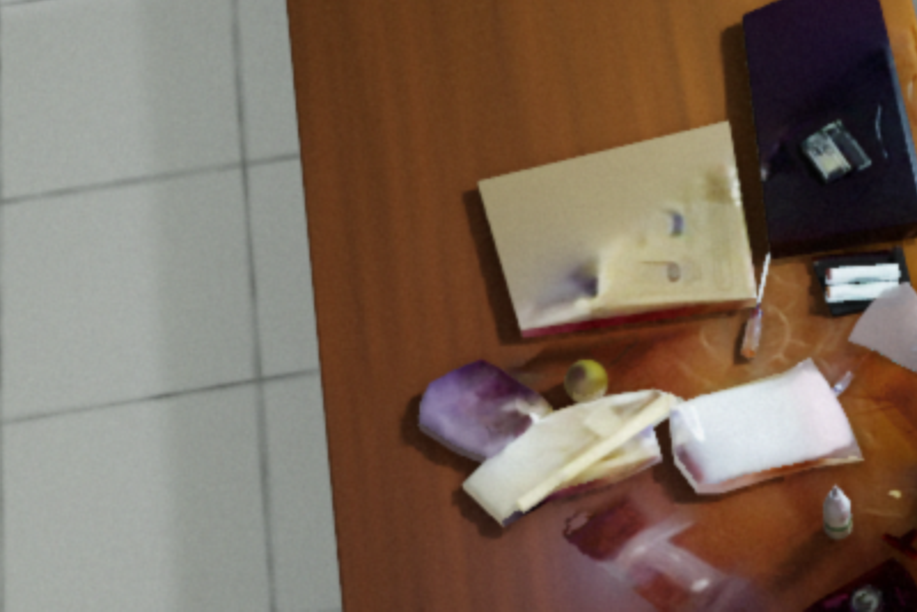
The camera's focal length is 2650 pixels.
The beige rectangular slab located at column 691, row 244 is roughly 0.25 m across.
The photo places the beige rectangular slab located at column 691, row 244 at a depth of 2.60 m.
